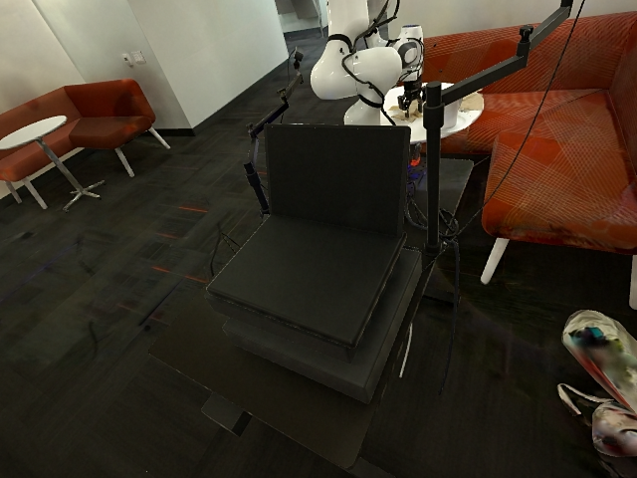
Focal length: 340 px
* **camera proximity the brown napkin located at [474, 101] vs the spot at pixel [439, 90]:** spot at pixel [439, 90]
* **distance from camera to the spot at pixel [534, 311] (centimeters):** 151
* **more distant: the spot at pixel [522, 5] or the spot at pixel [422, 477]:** spot at pixel [522, 5]
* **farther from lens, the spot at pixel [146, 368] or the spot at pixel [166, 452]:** spot at pixel [146, 368]
